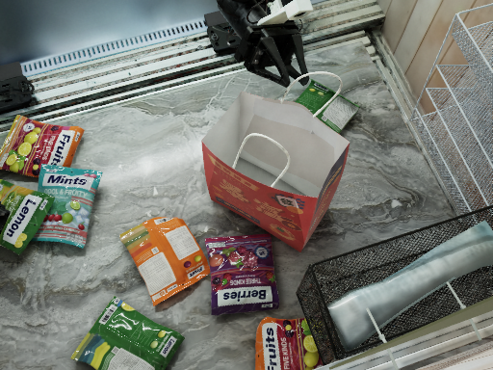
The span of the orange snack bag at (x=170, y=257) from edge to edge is 12.1 cm.
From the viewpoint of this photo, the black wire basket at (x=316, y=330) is 75.8 cm away.
